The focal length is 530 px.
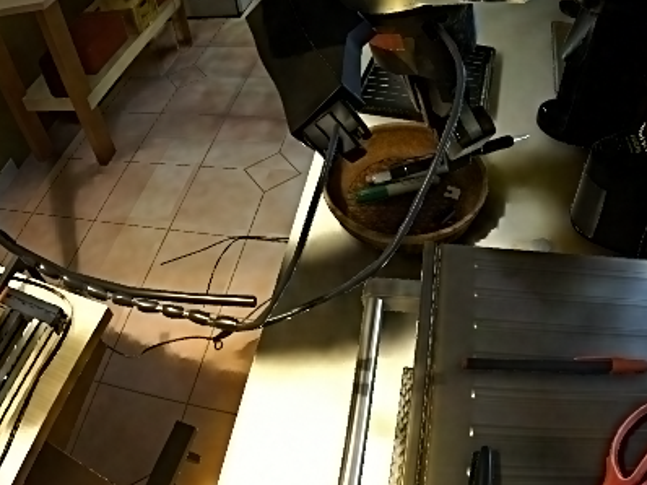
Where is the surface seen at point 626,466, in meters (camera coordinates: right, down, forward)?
(0.204, 0.154, 0.296)

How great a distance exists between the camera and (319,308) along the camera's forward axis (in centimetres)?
70.0

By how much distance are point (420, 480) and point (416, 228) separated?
491 mm

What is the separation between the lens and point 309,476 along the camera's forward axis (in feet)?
1.828

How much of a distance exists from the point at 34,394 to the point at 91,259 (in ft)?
4.260

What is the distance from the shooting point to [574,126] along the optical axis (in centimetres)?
83.1

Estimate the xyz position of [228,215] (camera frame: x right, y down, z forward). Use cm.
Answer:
(-38.3, -10.7, 209.9)

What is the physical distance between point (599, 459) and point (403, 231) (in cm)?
21.9

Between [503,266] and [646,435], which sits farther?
[503,266]

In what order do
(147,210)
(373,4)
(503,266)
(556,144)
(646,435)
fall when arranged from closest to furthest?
(373,4)
(646,435)
(503,266)
(556,144)
(147,210)

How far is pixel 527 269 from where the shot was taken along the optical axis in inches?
15.98

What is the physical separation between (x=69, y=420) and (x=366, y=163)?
78.0 centimetres

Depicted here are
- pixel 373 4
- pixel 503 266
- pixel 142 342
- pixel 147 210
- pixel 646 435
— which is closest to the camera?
pixel 373 4

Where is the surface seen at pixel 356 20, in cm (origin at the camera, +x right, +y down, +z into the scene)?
(1.9, -12.5, 28.0)

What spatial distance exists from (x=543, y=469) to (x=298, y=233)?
54.0 centimetres

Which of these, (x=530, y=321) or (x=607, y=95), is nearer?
(x=530, y=321)

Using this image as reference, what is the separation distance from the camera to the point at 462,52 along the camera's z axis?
0.305 meters

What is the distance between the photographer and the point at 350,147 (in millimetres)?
243

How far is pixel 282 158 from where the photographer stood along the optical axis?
7.523ft

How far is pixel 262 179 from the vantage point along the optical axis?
221.6 cm

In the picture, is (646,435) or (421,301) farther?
(421,301)

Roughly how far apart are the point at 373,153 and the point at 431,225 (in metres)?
0.172

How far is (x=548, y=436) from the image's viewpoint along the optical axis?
31.8cm
